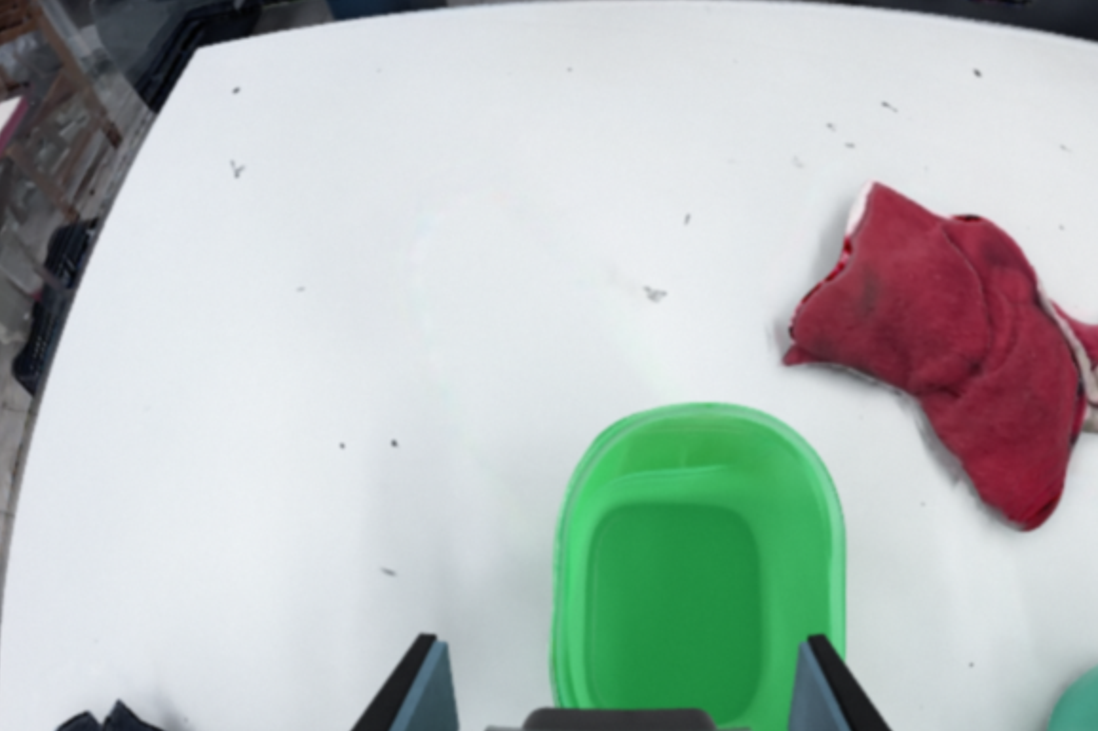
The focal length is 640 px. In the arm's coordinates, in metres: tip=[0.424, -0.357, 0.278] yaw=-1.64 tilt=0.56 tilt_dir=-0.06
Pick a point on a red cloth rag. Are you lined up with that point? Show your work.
Red cloth rag: pixel (912, 299)
Where the gripper would land: (626, 654)
Gap right in the image ≈ 0.217 m
Gap up in the image ≈ 0.239 m
Image right, in the arm's axes = (cos(yaw), sin(yaw)) = (cos(-1.64), sin(-1.64)) = (-0.069, -0.998)
Image up, in the arm's axes = (-sin(yaw), cos(yaw)) = (0.998, -0.069)
Move = gap right × image right + gap up × image up = 0.217 × (-0.069, -0.998) + 0.239 × (0.998, -0.069) = (0.224, -0.233) m
New position = tip + move = (0.424, -0.357) + (0.224, -0.233) = (0.648, -0.590) m
Length of the move = √(0.224² + (-0.233)²) = 0.323 m
Lined up (within 0.02 m)? 0.323 ≥ 0.02, so no
